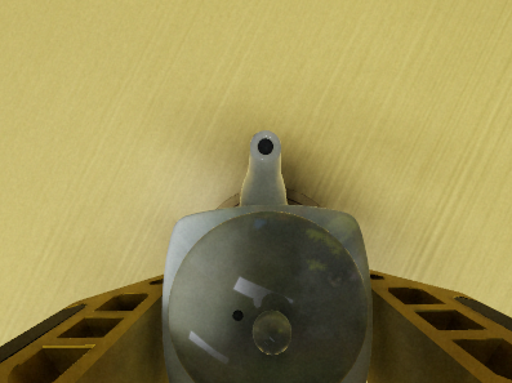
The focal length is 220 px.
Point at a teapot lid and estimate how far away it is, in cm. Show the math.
Pixel: (280, 274)
Opposite edges: (167, 313), (367, 313)
Size in pixels = 367 - 167 = 200 px
Real size ≈ 5.1 cm
Depth = focal length × real size / size in pixels = 220 × 5.1 / 200 = 5.6 cm
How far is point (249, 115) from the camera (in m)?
0.147
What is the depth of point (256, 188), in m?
0.079
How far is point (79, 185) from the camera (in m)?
0.149
